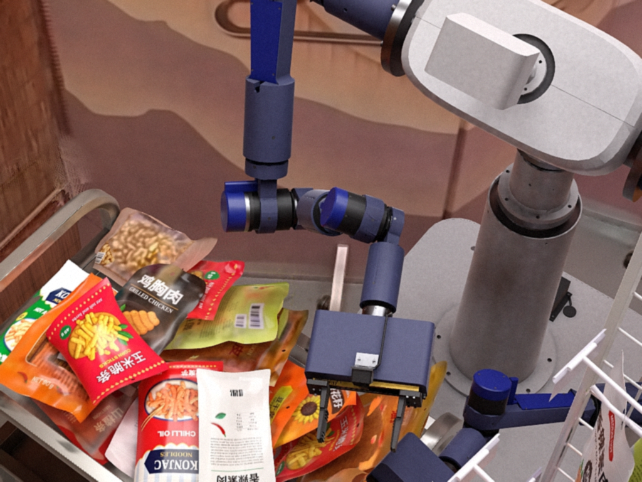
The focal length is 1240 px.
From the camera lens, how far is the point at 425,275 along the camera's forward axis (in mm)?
2629

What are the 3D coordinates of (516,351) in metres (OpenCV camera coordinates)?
(0.373, 0.210, 2.360)

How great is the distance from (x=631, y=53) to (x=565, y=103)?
0.334ft

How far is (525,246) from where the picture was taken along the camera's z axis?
2095 millimetres

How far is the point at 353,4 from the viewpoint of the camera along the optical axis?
1.754 m

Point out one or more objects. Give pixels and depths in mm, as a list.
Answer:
- black chicken packet (150, 287): 2082 mm
- clear peanut packet (139, 245): 2175 mm
- red snack packet (111, 348): 1995 mm
- white wire rack (593, 357): 1243 mm

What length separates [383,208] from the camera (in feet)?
5.179

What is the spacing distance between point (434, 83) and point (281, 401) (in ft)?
2.125

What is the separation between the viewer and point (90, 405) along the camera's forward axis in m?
2.012

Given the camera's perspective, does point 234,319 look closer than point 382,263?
No

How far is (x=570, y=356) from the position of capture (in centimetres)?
252.3

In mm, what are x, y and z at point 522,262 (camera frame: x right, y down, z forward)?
(347, 36, 2131)

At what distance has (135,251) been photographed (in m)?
2.169

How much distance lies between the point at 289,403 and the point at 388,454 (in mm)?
436

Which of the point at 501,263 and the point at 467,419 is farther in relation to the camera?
the point at 501,263

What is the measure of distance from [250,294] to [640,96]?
0.798m

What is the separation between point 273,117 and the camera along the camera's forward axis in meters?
1.822

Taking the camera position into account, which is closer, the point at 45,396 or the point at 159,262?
the point at 45,396
